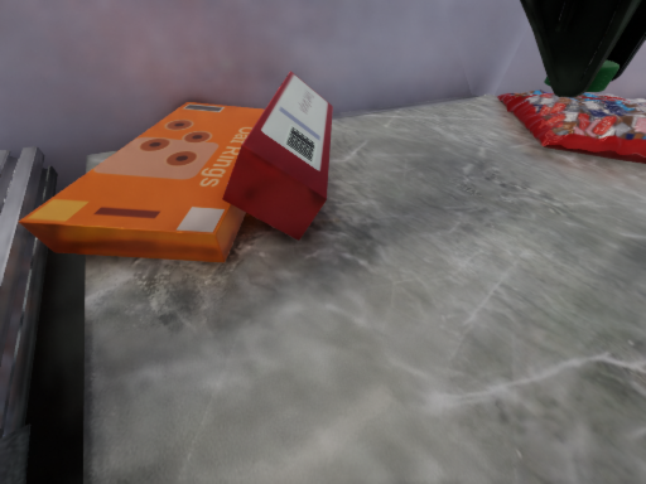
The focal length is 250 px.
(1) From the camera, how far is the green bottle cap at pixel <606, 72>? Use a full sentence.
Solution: Judging by eye, the green bottle cap at pixel <606, 72> is 0.135 metres from the camera.
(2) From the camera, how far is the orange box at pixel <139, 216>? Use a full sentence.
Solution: Measured from the camera, the orange box at pixel <139, 216> is 0.138 metres away.
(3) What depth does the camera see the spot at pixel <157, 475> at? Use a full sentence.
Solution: The spot at pixel <157, 475> appears at a camera distance of 0.087 metres.
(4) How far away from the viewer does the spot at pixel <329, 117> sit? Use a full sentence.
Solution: The estimated depth of the spot at pixel <329, 117> from the camera is 0.247 metres.
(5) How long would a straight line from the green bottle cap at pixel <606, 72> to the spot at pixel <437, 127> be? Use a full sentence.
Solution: The distance from the green bottle cap at pixel <606, 72> to the spot at pixel <437, 127> is 0.238 metres.
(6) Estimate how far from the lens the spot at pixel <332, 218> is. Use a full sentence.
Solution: The range from the camera to the spot at pixel <332, 218> is 0.194 metres.
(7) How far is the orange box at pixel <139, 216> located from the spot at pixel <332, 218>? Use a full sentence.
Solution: The real-world distance between the orange box at pixel <139, 216> and the spot at pixel <332, 218> is approximately 0.122 metres.
